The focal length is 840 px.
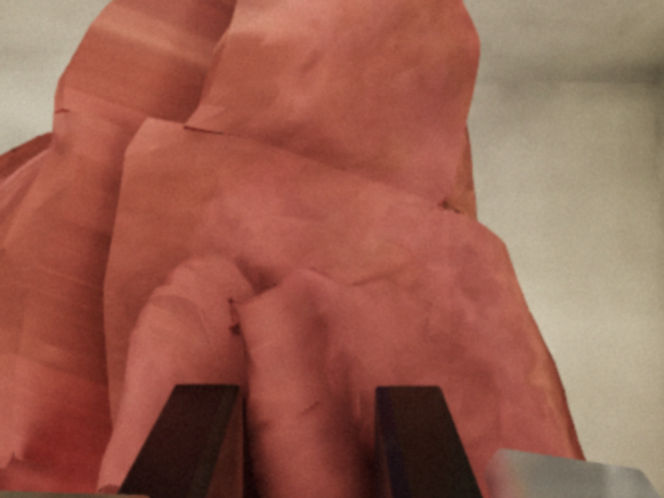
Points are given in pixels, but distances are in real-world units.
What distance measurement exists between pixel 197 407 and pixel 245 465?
13 millimetres

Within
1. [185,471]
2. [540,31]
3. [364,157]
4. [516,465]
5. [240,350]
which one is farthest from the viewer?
[540,31]

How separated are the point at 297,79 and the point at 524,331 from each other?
0.045 metres

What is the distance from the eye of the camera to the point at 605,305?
29.5cm

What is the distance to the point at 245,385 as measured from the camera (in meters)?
0.089

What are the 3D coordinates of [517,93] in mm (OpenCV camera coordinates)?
(68, -57, 308)

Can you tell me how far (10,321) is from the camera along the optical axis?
0.362ft

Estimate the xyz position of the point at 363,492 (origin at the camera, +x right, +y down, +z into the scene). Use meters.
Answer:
(0.003, 0.023, 0.081)

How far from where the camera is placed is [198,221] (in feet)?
0.339

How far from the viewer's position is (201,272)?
0.092 metres

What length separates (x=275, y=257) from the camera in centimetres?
9.9

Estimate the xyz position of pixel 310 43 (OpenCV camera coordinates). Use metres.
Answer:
(-0.003, -0.025, 0.103)

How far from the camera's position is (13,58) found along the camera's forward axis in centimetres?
31.3

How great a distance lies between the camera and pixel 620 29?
27.9 cm

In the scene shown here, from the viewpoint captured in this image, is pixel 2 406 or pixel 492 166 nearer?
pixel 2 406

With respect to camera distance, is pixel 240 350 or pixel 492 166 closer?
pixel 240 350

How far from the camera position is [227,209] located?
10.3cm

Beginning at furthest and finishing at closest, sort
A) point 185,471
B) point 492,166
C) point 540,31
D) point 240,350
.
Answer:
point 492,166
point 540,31
point 240,350
point 185,471

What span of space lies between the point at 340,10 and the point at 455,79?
2.4cm

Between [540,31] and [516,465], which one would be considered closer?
[516,465]

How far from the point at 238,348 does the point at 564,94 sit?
24.6cm

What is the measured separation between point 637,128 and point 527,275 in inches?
2.66
